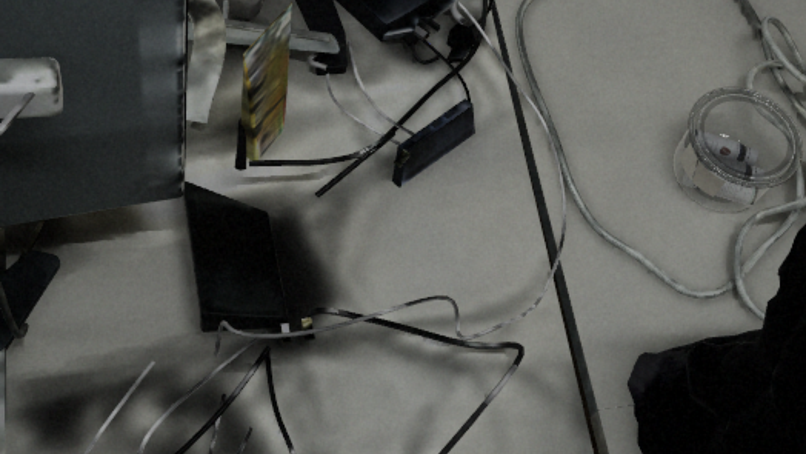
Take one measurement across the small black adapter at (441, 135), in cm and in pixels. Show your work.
Physical span: about 10.6 cm
Endpoints: (393, 170), (473, 113)
Apparent span = sqrt((473 - 393)^2 + (170 - 113)^2) = 98 px
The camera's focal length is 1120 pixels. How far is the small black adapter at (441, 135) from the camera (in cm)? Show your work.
Depth = focal length * physical span / apparent span = 1120 * 10.6 / 98 = 121.1 cm
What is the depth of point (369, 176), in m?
1.132
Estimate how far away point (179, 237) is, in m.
1.052
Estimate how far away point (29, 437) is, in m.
0.935
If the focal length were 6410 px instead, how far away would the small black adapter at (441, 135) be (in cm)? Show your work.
Depth = focal length * physical span / apparent span = 6410 * 10.6 / 98 = 693.3 cm
